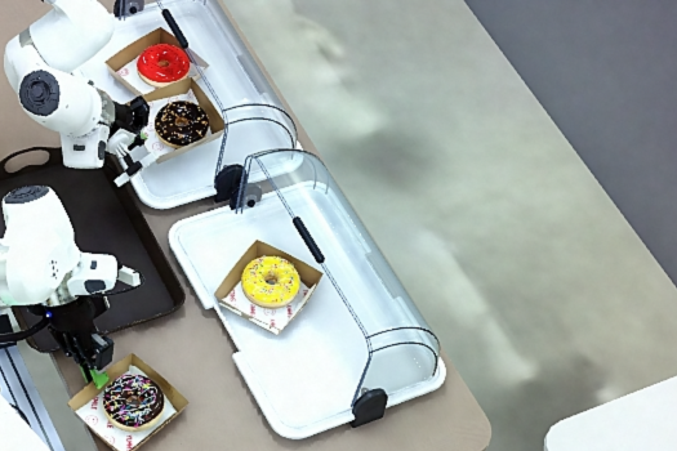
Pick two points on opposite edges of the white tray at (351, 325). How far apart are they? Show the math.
Physical size ≈ 28.3 cm
Opposite edges: (230, 334), (381, 250)
Apparent size = √((381 - 230)² + (334 - 250)²) = 173 px
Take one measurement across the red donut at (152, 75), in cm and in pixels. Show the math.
Physical size ≈ 9.5 cm
Opposite edges: (138, 73), (186, 55)
Apparent size = √((186 - 138)² + (73 - 55)²) = 51 px
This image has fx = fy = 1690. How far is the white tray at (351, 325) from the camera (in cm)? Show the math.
Depth = focal length · physical size / apparent size = 1690 · 28.3 / 173 = 276.5 cm
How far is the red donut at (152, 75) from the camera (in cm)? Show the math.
Depth = focal length · physical size / apparent size = 1690 · 9.5 / 51 = 314.8 cm
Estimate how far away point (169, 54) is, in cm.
305.2
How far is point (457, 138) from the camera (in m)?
4.271
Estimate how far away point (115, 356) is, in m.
2.695
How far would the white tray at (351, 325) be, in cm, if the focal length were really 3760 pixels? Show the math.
Depth = focal length · physical size / apparent size = 3760 · 28.3 / 173 = 615.1 cm
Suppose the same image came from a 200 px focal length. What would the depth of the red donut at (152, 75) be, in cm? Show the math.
Depth = focal length · physical size / apparent size = 200 · 9.5 / 51 = 37.3 cm
